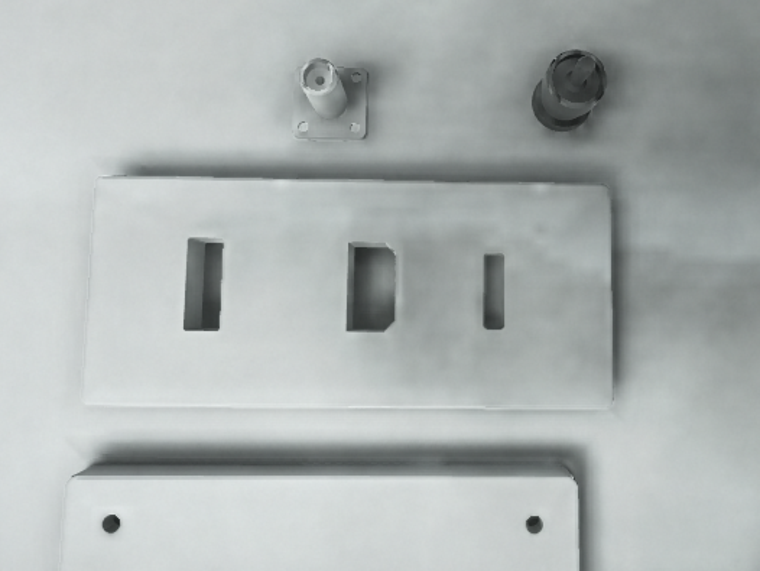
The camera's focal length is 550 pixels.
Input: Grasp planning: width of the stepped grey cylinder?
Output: 13mm
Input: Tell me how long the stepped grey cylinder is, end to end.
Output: 19mm
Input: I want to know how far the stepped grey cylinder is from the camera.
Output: 122mm
